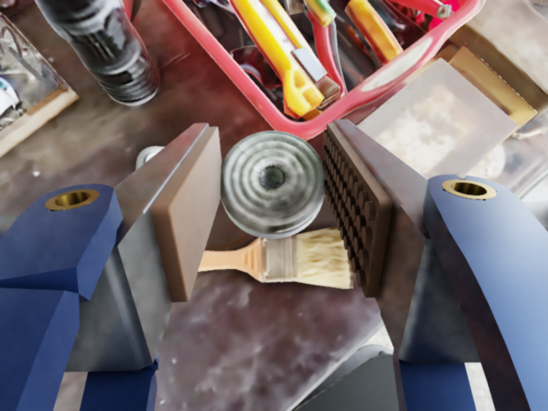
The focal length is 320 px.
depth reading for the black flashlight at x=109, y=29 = 22.9 cm.
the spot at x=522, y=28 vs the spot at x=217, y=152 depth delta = 20.0 cm.
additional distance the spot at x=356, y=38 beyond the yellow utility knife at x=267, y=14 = 4.7 cm.
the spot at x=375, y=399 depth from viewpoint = 59.6 cm.
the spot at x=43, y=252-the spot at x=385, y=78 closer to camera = The spot at x=43, y=252.
